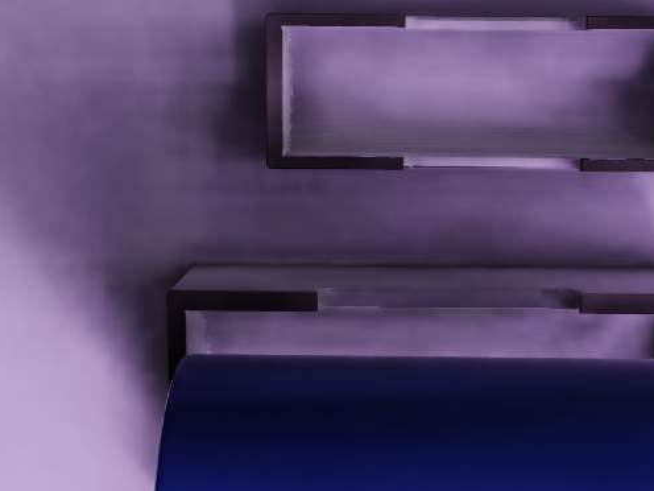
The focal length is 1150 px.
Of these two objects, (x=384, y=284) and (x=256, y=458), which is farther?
(x=384, y=284)

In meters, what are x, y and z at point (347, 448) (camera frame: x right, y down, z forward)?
(0.002, 0.018, 0.103)

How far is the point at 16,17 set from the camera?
0.151 m

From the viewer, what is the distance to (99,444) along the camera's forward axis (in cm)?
15.9

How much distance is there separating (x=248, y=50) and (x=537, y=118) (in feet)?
0.126

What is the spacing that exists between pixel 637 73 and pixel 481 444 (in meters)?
0.066

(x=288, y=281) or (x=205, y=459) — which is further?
(x=288, y=281)

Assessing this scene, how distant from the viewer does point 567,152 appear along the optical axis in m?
0.145

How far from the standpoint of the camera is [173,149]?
15.3cm

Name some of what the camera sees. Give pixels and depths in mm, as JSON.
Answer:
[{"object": "large blue cylinder", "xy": [277, 466], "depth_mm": 102}]

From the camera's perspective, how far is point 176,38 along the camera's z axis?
15.1 cm

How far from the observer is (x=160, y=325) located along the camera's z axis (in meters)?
0.156

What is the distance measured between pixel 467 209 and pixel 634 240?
23 millimetres

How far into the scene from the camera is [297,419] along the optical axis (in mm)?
105

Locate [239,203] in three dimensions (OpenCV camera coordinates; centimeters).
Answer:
(-1.2, -0.5, 15.3)

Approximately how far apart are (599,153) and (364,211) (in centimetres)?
3.1

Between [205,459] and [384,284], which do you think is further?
[384,284]

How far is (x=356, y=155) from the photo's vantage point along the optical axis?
140 millimetres
